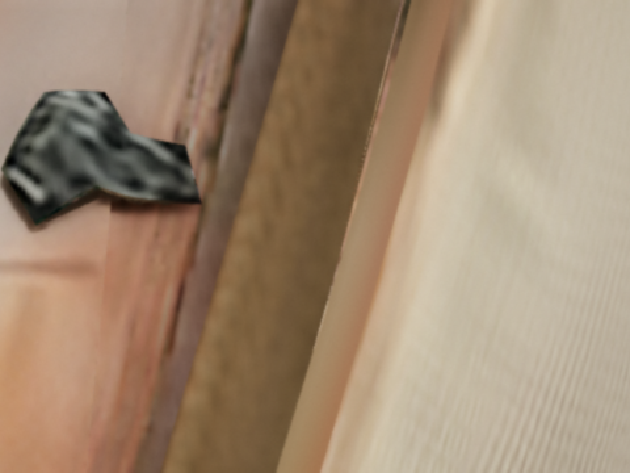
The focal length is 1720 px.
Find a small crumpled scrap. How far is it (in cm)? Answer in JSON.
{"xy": [83, 138], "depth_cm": 28.5}
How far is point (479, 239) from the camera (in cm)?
12.8
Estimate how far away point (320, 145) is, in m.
0.15
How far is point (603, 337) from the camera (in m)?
0.16
